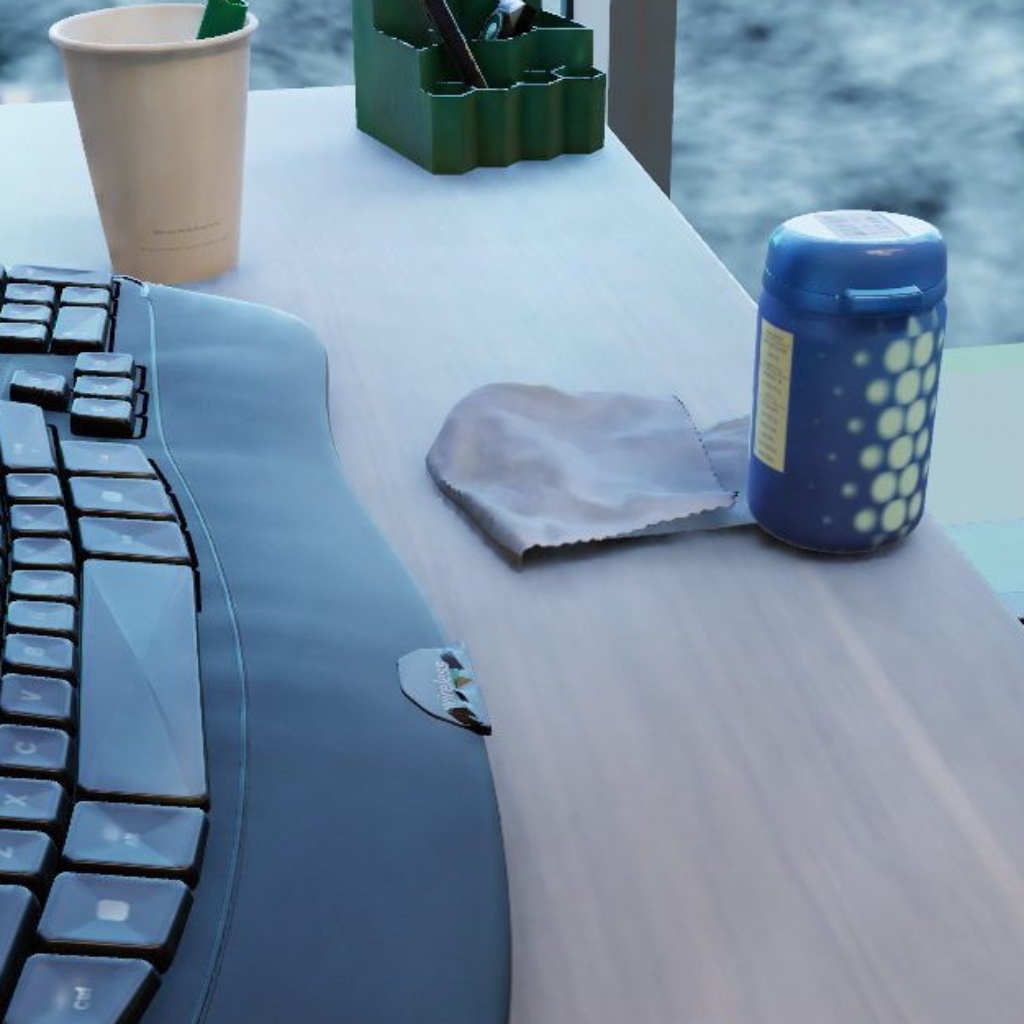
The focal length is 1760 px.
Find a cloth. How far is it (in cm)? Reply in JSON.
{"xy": [557, 443], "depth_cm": 60.3}
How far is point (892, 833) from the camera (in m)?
0.430
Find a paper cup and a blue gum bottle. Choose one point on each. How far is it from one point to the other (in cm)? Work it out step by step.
Paper cup: at (153, 156), depth: about 74.8 cm
Blue gum bottle: at (820, 430), depth: about 52.9 cm
Offset in the image plane: about 27.2 cm
Depth offset = 74.8 - 52.9 = 21.9 cm
Total distance = sqrt(offset in the image plane^2 + depth offset^2) = sqrt(27.2^2 + 21.9^2) = 34.9 cm
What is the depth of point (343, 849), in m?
0.386
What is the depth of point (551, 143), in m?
0.936
